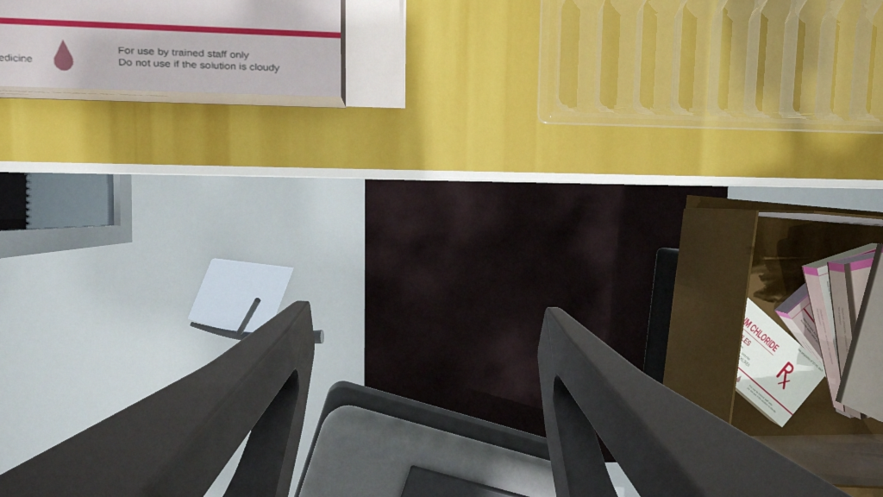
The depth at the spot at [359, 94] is 239 mm.
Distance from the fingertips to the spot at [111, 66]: 174 mm.
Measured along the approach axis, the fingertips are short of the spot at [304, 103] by 136 mm.
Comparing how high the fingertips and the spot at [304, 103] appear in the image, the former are lower.
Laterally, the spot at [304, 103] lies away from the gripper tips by 54 mm left.
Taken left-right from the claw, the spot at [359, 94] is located 32 mm left.
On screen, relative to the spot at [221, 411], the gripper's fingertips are higher.
